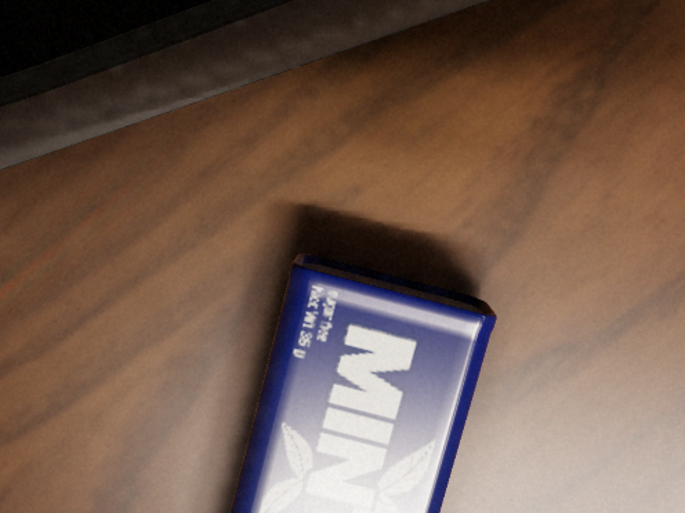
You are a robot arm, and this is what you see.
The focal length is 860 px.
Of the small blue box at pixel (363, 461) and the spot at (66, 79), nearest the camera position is the spot at (66, 79).
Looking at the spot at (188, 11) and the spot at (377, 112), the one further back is the spot at (377, 112).
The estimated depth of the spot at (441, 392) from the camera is 16.0 centimeters.
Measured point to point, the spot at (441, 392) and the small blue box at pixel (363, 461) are 2.0 centimeters apart.
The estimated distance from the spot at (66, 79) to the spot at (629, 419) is 13.8 centimeters.
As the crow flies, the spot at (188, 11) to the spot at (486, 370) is 11.2 centimeters.
